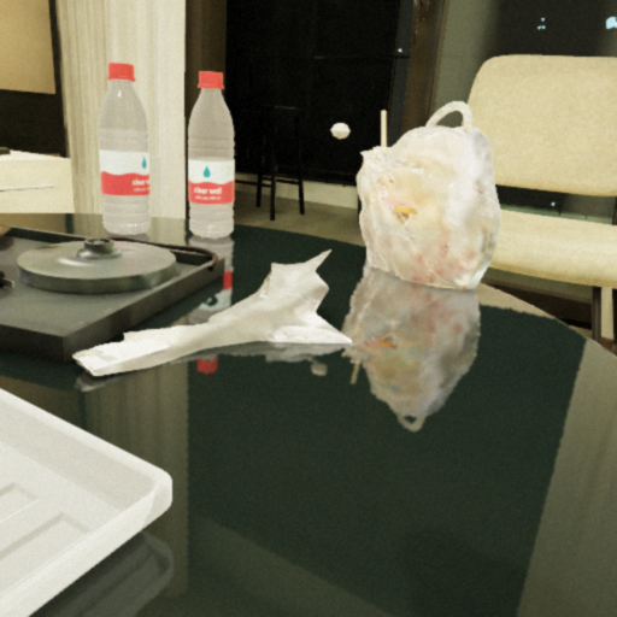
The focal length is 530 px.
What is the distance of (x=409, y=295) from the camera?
0.543 meters

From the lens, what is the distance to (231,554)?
20.5 centimetres

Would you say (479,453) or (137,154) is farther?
(137,154)

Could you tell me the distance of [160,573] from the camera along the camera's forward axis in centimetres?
19.4

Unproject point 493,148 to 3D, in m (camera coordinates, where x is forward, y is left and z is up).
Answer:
(1.666, -0.577, 0.498)

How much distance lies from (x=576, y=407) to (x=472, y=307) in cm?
19.3

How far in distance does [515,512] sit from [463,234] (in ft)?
1.157

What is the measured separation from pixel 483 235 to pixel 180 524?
1.416 feet

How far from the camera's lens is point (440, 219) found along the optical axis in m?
0.546

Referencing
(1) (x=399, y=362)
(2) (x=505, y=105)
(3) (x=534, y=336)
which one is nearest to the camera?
(1) (x=399, y=362)

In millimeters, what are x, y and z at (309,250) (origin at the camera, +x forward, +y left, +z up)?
(706, -1, 77)

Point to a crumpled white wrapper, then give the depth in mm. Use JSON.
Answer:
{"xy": [282, 303], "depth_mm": 427}

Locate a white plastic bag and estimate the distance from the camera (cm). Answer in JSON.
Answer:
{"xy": [441, 213], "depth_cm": 54.1}

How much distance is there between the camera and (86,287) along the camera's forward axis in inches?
17.74

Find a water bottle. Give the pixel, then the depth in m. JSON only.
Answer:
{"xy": [128, 209], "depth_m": 0.688}

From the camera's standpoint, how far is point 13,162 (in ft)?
5.314

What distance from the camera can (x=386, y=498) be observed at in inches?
9.56

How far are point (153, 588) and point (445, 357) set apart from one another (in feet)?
0.893

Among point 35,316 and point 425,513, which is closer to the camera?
point 425,513

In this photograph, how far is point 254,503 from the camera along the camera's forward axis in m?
0.233
